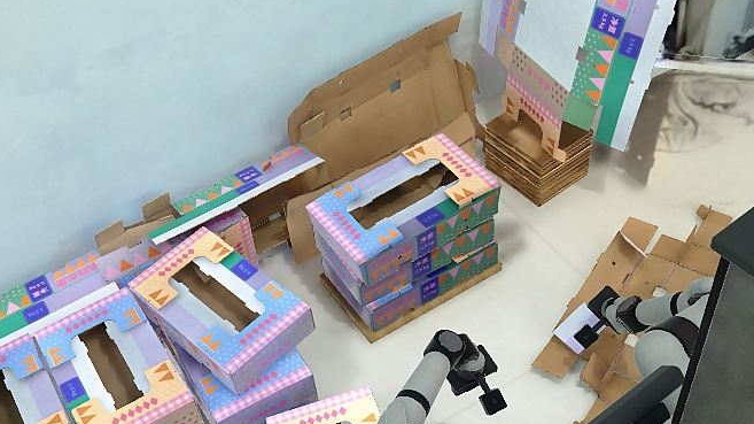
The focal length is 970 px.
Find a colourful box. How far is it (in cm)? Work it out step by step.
Location: (214, 293)
Edge pixels: (184, 349), (256, 266)
Size in the image = sqrt((256 - 184)^2 + (349 - 266)^2) = 110 px
Real size ≈ 26.3 cm
Depth = focal length * real size / size in the image = 970 * 26.3 / 110 = 231.9 cm
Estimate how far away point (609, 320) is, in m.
2.170
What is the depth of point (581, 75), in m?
2.394
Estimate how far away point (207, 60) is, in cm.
241.2
